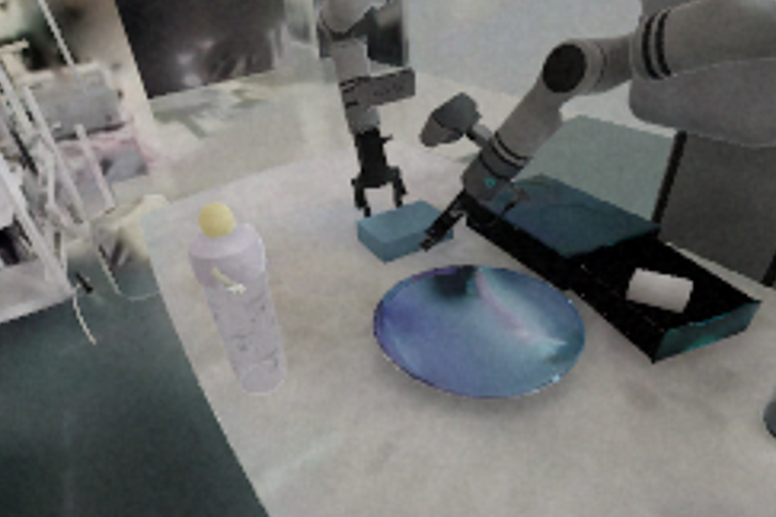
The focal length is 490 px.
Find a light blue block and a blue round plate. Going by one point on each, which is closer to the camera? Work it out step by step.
Light blue block: at (407, 231), depth ≈ 79.8 cm
Blue round plate: at (506, 346), depth ≈ 60.9 cm
Comparison: 60.9 < 79.8
Closer: blue round plate
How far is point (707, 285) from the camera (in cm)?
61.7
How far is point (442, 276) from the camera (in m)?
0.721
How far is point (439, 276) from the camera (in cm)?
72.1
